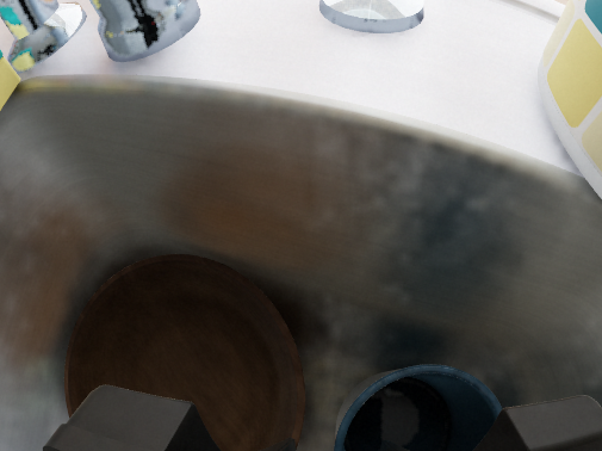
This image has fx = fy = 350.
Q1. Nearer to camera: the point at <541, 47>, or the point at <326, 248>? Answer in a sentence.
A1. It looks like the point at <541, 47> is nearer.

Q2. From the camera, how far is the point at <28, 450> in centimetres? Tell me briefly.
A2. Roughly 17.0 centimeters.

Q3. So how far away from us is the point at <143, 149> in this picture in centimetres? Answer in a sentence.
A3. The point at <143, 149> sits about 13.4 centimeters away.

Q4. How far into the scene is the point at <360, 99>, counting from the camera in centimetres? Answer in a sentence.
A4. That's 8.5 centimeters.

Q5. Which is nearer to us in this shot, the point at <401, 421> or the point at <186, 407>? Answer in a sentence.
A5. The point at <186, 407> is closer.

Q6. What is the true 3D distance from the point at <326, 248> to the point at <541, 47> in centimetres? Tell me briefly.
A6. Straight line: 12.7 centimeters.

